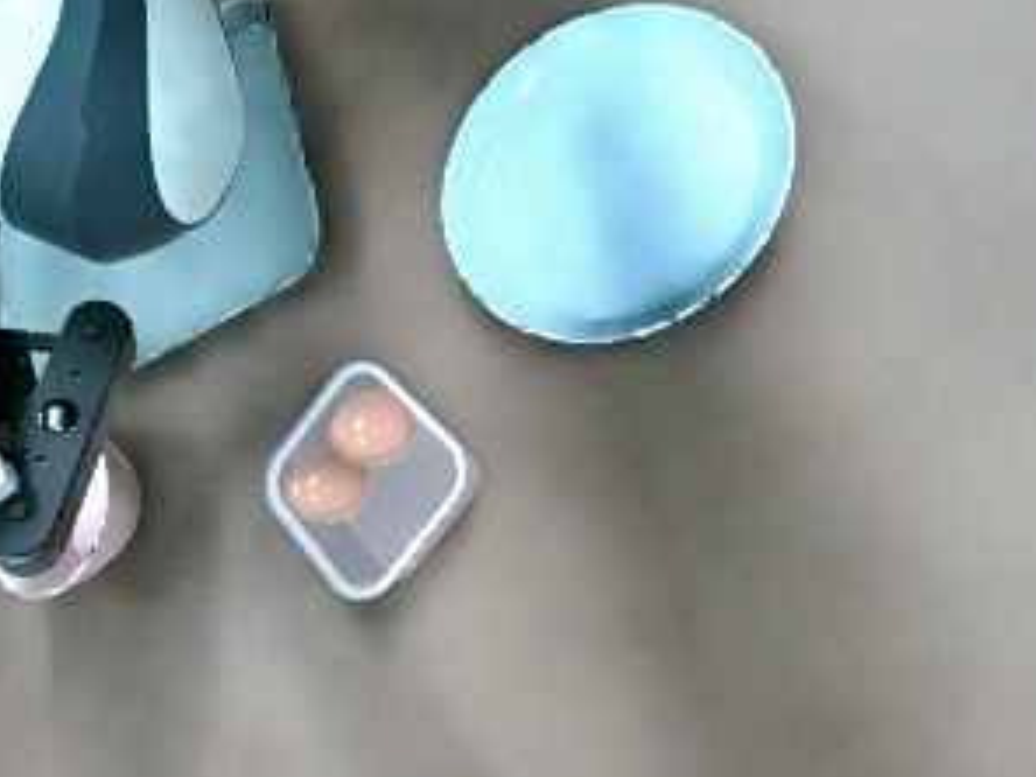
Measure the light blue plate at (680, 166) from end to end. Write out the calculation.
Physical size ≈ 18.7 cm
Edges: (486, 305), (750, 42)
Size in the image = sqrt((750 - 486)^2 + (305 - 42)^2) = 373 px
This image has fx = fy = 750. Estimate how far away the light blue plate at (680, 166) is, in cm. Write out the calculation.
Distance = focal length * physical size / size in the image = 750 * 18.7 / 373 = 37.6 cm
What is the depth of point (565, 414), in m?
0.401
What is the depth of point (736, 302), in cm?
37.4
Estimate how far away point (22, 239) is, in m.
0.651
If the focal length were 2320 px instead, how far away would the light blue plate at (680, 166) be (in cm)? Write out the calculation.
Distance = focal length * physical size / size in the image = 2320 * 18.7 / 373 = 116.3 cm
